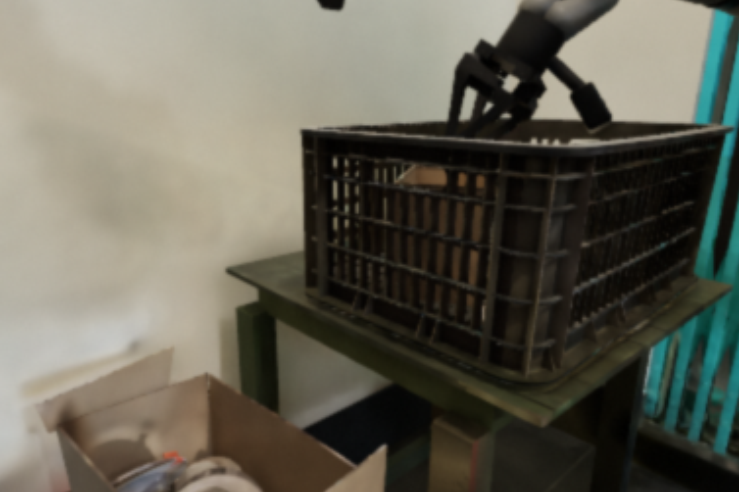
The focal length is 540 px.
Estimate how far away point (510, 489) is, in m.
1.082
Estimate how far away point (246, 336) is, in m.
0.768
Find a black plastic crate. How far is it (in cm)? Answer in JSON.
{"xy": [575, 212], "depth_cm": 44.2}
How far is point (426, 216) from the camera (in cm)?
55.6
